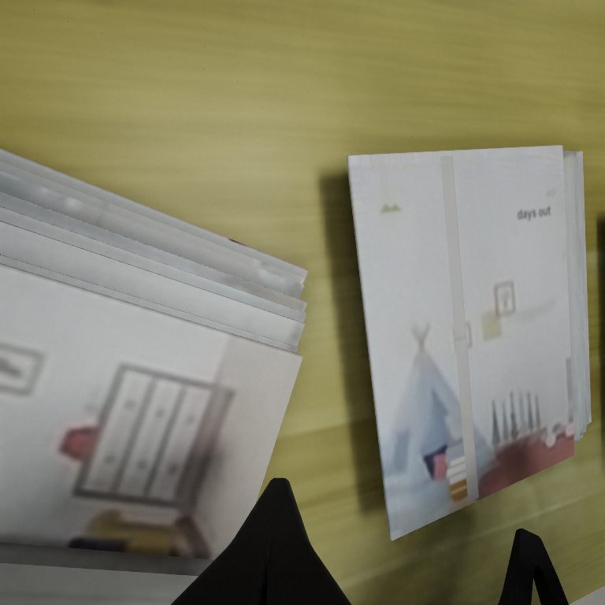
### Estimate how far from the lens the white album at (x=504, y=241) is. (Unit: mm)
Roughly 201 millimeters.

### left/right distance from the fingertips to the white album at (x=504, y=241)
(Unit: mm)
107 millimeters to the right.

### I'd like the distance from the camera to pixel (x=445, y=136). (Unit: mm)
Roughly 212 millimeters.

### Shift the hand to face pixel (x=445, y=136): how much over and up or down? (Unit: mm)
82 millimeters to the right and 103 millimeters up.

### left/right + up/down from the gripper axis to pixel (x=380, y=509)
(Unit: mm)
48 millimeters to the right and 89 millimeters down.

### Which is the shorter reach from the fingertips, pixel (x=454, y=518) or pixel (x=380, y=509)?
Pixel (x=380, y=509).

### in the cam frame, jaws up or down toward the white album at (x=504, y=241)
Up.

